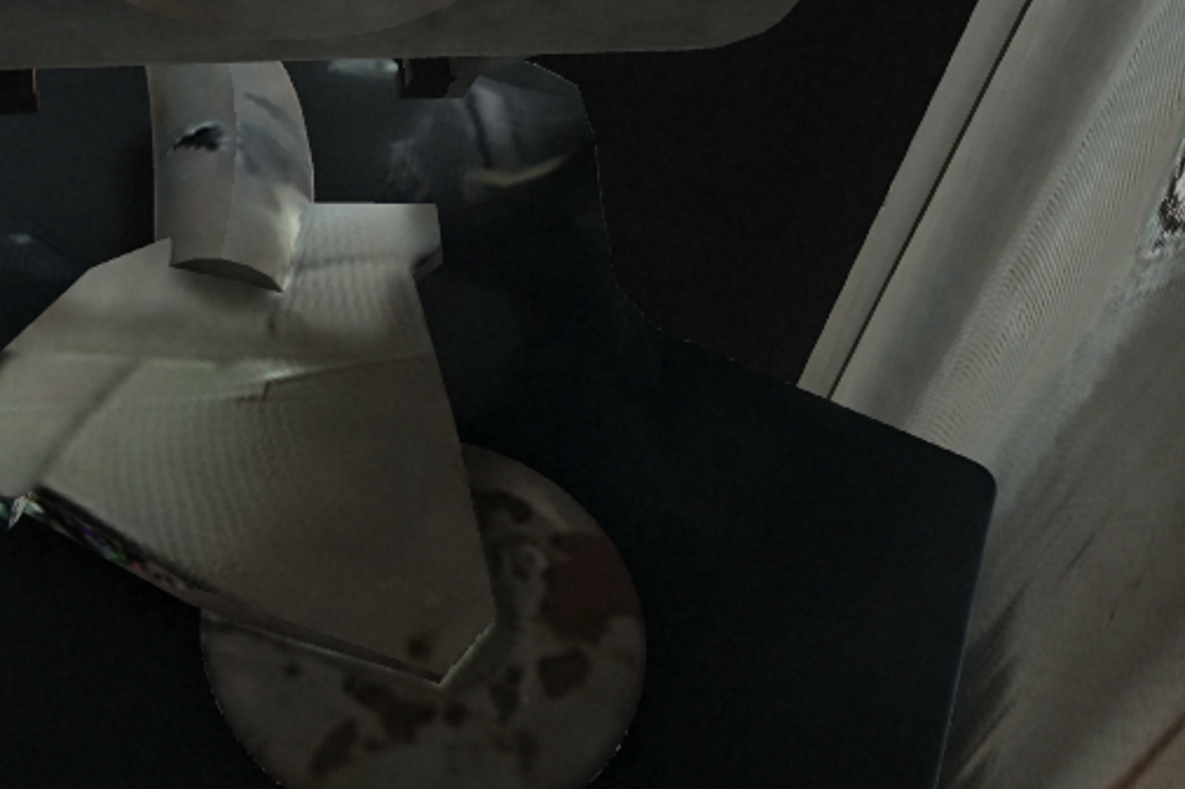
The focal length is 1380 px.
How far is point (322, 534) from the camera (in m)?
0.24
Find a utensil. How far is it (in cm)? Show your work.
Position in the image: (453, 649)
Edge pixels: (89, 270), (636, 709)
Apparent span = √((636 - 89)² + (709 - 270)²) = 701 px
Real span ≈ 12.7 cm
Depth = focal length × real span / apparent span = 1380 × 12.7 / 701 = 25.0 cm
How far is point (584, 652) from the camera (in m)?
0.24
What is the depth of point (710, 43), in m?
0.26
